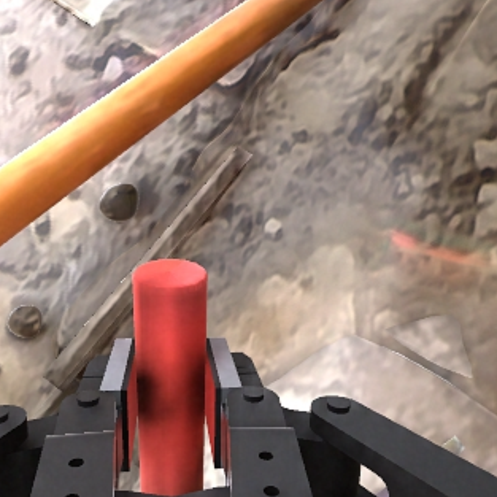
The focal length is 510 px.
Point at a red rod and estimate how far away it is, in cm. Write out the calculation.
Position in the image: (183, 385)
Edge pixels: (136, 377), (204, 377)
Span in pixels = 204 − 136 = 68 px
Actual span ≈ 1.9 cm
Distance from the camera = focal length × actual span / span in pixels = 510 × 1.9 / 68 = 14.2 cm
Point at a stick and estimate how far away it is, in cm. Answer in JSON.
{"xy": [77, 353], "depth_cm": 73.6}
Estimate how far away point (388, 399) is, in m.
0.602
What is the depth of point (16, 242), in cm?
88.1
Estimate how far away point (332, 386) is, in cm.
62.5
